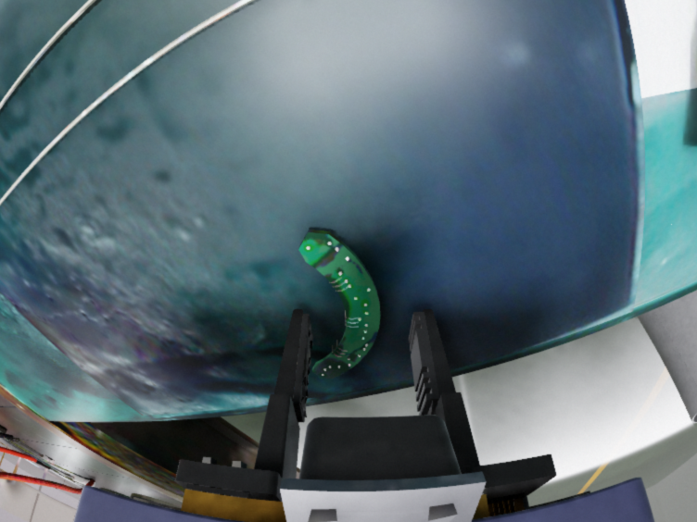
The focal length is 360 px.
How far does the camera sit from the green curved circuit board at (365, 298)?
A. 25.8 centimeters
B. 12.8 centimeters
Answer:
B. 12.8 centimeters
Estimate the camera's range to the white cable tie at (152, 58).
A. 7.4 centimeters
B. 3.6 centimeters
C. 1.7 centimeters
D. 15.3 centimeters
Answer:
A. 7.4 centimeters
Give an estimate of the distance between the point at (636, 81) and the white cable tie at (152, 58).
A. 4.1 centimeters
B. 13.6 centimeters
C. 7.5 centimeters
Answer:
B. 13.6 centimeters
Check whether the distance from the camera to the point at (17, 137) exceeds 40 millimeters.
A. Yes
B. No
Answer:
A. Yes
